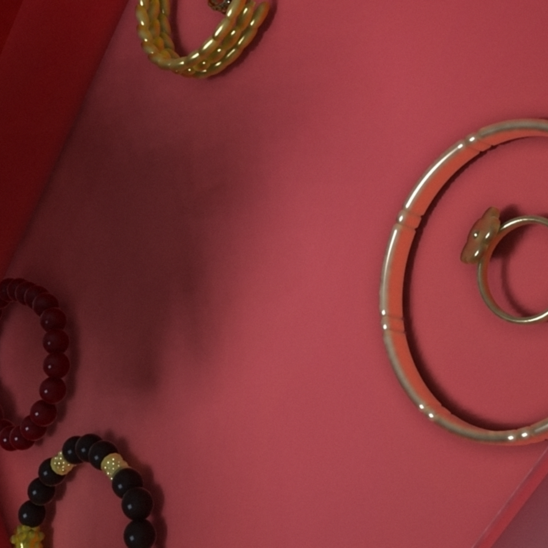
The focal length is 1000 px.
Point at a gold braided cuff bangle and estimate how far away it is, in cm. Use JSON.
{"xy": [193, 64], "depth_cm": 25.9}
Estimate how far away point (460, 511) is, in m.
0.184
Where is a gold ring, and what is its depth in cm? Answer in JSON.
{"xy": [488, 232], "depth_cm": 17.7}
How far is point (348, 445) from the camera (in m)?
0.209
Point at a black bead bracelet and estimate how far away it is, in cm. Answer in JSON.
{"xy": [77, 451], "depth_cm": 27.6}
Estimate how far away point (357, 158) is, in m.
0.221
